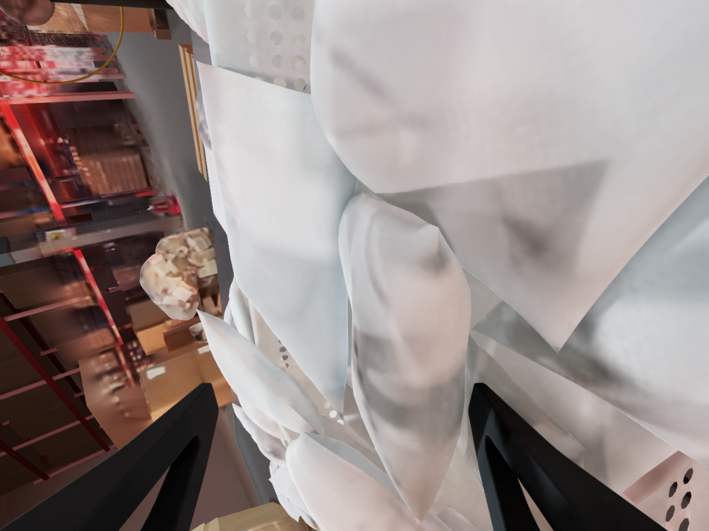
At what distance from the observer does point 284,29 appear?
20.4 centimetres

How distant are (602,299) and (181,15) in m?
0.55

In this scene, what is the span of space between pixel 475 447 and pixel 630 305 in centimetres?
6.2

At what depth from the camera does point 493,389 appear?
0.11m

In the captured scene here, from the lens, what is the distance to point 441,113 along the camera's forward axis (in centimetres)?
8.1

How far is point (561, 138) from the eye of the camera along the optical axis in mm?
63

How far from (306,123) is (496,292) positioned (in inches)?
3.57

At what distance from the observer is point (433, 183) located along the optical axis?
0.302 feet

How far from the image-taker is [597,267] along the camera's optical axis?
0.07 metres

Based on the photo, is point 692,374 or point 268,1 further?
point 268,1

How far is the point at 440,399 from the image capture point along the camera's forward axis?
0.10 meters

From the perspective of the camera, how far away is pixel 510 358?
0.481 feet

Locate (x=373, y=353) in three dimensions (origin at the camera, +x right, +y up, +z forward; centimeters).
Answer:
(0.5, -2.3, 9.4)

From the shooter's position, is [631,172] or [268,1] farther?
[268,1]

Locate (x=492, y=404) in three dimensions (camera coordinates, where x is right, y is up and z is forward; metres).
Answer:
(0.038, -0.039, 0.100)

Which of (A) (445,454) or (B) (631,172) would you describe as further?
(A) (445,454)
